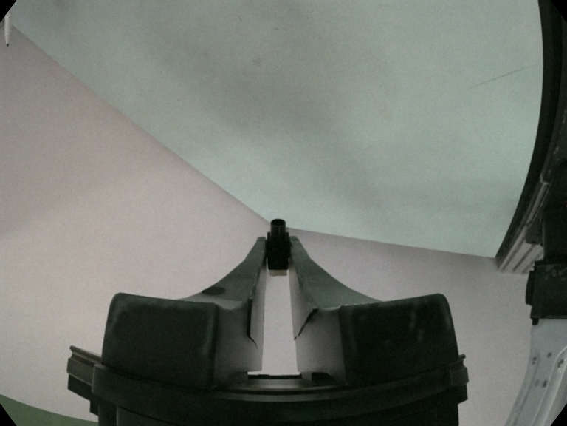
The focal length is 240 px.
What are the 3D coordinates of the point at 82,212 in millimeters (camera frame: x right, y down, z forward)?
(-485, -1, 421)

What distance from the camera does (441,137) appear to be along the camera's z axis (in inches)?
8.12

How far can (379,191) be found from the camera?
1.193ft

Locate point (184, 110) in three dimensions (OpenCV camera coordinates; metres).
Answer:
(-0.172, -0.179, 0.360)

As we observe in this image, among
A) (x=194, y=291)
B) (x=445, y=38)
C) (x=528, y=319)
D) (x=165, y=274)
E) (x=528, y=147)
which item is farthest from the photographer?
(x=194, y=291)

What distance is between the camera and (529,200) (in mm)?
208

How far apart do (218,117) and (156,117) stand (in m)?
0.19

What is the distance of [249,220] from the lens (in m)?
0.80

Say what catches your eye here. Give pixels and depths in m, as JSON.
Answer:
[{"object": "black pen cap", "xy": [273, 239], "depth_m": 0.138}]

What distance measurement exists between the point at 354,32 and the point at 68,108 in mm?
624

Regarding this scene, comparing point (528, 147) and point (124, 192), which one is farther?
point (124, 192)

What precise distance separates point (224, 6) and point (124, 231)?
1.810ft

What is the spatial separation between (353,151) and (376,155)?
1.30 inches

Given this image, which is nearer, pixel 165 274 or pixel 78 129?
pixel 78 129

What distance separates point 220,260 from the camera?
28.68 inches

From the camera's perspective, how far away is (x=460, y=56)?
11.9 cm

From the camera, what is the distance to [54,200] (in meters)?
0.36

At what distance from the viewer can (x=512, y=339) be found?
0.29m
